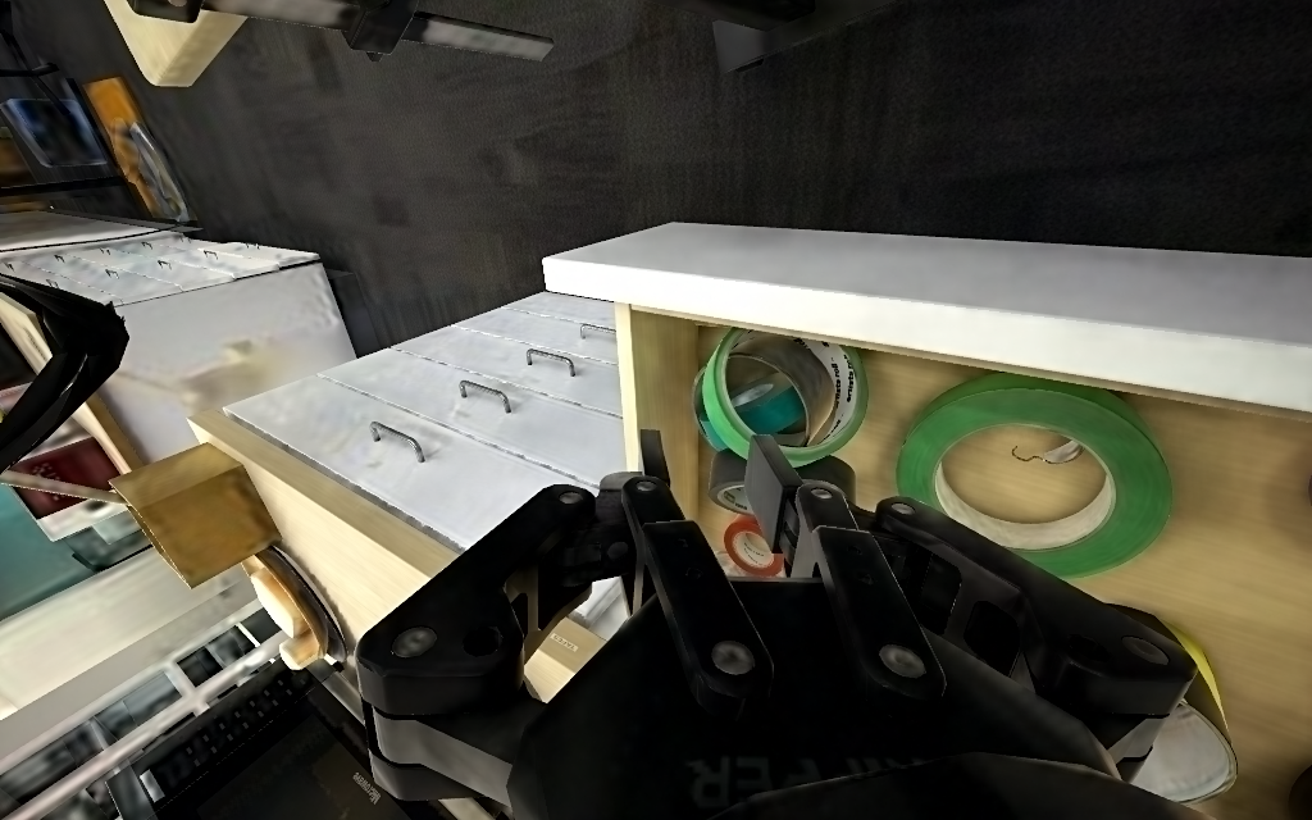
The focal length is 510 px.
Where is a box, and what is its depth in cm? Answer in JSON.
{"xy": [182, 516], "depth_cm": 64.4}
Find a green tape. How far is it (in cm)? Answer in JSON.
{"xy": [848, 374], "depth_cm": 29.6}
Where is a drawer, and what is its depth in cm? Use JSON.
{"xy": [537, 418], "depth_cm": 72.5}
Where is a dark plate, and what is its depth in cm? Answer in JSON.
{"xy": [336, 651], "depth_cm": 83.9}
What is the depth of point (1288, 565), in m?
0.242
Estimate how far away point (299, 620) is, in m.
0.763
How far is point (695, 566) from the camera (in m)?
0.090
